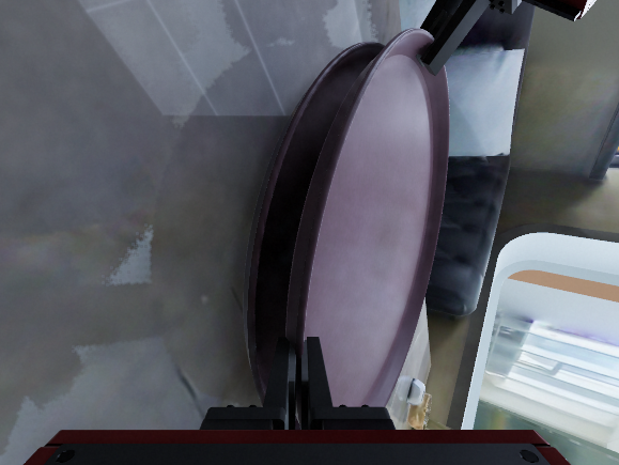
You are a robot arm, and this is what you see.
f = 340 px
foreground pick, the surface at (x=120, y=442) vs the surface at (x=476, y=70): surface at (x=120, y=442)
sensor-to-surface at (x=506, y=149) distance (millimetres): 1188
direct distance the surface at (x=570, y=6)–the surface at (x=120, y=442) (millimetres): 351
the surface at (x=570, y=6) depth (millimetres): 239
the surface at (x=328, y=343) / the surface at (x=392, y=135) distance (millimetres): 168
